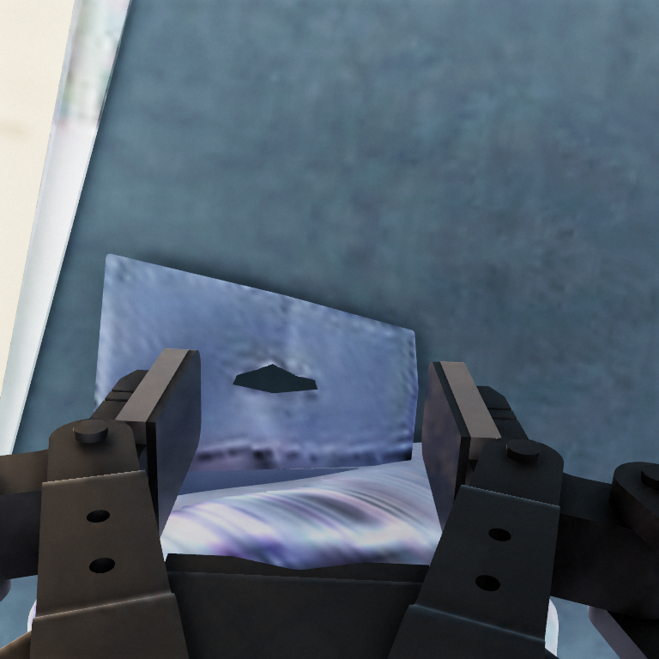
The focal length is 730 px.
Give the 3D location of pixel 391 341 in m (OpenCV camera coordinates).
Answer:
(0.018, 0.004, 0.211)

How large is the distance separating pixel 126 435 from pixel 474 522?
0.054 meters

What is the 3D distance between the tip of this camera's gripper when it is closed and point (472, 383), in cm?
3.4

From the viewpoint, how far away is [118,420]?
11.7 centimetres

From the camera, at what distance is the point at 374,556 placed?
0.452 feet

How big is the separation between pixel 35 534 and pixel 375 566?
0.170 ft

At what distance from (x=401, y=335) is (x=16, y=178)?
11.2 centimetres

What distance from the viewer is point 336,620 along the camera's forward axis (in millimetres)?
75

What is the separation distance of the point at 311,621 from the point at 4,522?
5.2 centimetres

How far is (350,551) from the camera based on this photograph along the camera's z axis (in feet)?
0.453

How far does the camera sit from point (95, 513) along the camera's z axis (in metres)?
0.082

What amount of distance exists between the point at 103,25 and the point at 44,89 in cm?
2.8

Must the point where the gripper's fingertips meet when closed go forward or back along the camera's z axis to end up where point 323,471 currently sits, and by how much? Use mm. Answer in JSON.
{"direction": "forward", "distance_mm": 32}

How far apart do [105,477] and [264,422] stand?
95mm

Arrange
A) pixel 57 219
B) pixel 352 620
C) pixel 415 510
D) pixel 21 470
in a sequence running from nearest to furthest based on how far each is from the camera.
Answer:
pixel 352 620
pixel 21 470
pixel 415 510
pixel 57 219

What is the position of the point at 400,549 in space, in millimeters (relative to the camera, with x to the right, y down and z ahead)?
(14, 42, 141)

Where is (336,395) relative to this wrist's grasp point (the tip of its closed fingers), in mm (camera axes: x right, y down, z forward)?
(5, 2, 44)

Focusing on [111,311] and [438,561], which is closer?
[438,561]

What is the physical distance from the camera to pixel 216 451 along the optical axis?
0.175 meters

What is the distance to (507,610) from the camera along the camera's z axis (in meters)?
0.069

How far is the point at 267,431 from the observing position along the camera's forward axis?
183 millimetres

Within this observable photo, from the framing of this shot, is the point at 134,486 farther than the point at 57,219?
No

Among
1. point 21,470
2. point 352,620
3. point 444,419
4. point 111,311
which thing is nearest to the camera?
point 352,620

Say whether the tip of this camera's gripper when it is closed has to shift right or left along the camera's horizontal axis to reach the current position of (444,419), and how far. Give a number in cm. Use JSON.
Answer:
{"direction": "right", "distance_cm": 2.4}

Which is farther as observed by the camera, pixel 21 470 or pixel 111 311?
pixel 111 311

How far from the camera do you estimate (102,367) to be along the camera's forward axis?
0.567ft

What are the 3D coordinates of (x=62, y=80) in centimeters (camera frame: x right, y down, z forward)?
(-7.2, -6.7, 19.5)
